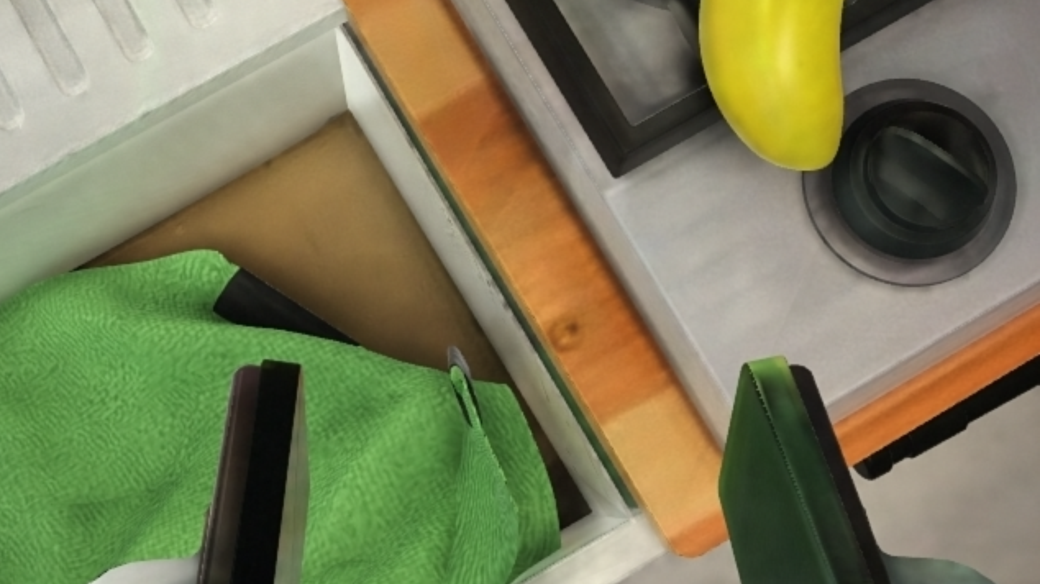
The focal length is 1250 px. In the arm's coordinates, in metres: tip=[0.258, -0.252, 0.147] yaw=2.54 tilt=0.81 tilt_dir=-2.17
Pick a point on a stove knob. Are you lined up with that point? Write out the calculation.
Stove knob: at (906, 148)
Spot straight below the gripper: (455, 449)
Error right in the picture ≈ 0.098 m
Error up in the picture ≈ 0.065 m
Picture right, in the arm's axes = (cos(yaw), sin(yaw)) = (cos(2.54), sin(2.54)) = (-0.824, 0.566)
Picture up, in the arm's axes = (-sin(yaw), cos(yaw)) = (-0.566, -0.824)
Move = error right × picture right + error up × picture up = 0.098 × (-0.824, 0.566) + 0.065 × (-0.566, -0.824) = (-0.118, 0.002) m
Goal = tip + move = (0.258, -0.252) + (-0.118, 0.002) = (0.140, -0.250) m
Distance to move = √((-0.118)² + 0.002²) = 0.118 m
Lined up (within 0.02 m)? 0.118 ≥ 0.02, so no
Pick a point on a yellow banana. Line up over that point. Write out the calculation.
Yellow banana: at (784, 77)
Spot straight below the gripper: (455, 449)
Error right in the picture ≈ 0.063 m
Error up in the picture ≈ 0.071 m
Picture right, in the arm's axes = (cos(yaw), sin(yaw)) = (cos(2.54), sin(2.54)) = (-0.824, 0.566)
Picture up, in the arm's axes = (-sin(yaw), cos(yaw)) = (-0.566, -0.824)
Move = error right × picture right + error up × picture up = 0.063 × (-0.824, 0.566) + 0.071 × (-0.566, -0.824) = (-0.092, -0.023) m
Goal = tip + move = (0.258, -0.252) + (-0.092, -0.023) = (0.166, -0.275) m
Distance to move = √((-0.092)² + (-0.023)²) = 0.095 m
Lined up to begin with (within 0.02 m)? 0.095 ≥ 0.02, so no
